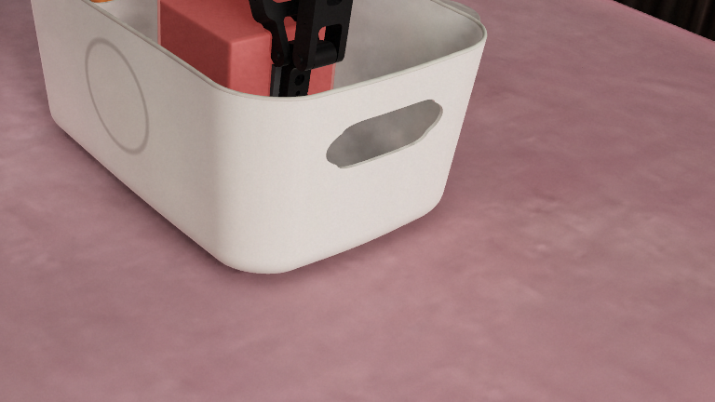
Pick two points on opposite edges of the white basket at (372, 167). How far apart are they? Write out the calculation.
Real size ≈ 21.8 cm
Opposite edges: (70, 136), (458, 136)
Size in the image = 458 - 70 = 388 px
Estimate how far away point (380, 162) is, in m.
0.514
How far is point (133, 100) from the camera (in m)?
0.524
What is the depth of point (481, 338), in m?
0.499
